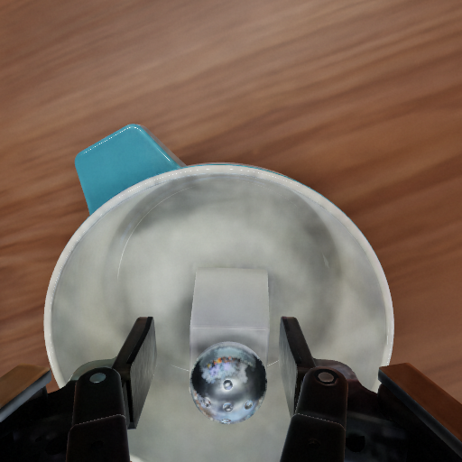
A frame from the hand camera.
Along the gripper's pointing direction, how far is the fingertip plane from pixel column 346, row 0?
4.3 cm

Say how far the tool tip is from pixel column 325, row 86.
12.1 cm

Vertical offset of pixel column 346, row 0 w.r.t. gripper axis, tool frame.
up by 13.8 cm

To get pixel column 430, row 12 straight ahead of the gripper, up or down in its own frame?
up

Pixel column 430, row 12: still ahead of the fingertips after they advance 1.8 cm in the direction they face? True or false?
true

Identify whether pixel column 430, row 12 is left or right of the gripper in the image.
right

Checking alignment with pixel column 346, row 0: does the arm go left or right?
right

